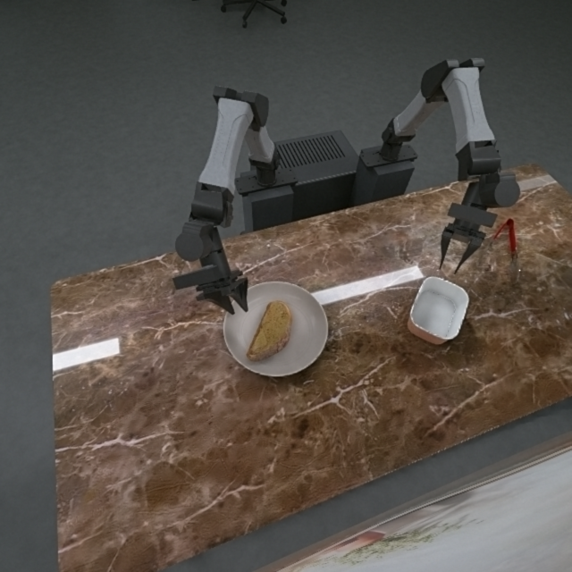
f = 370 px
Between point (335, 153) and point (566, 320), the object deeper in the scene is point (335, 153).
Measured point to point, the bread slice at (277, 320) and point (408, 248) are 462 mm apart.
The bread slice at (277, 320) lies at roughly 896 mm from the camera.
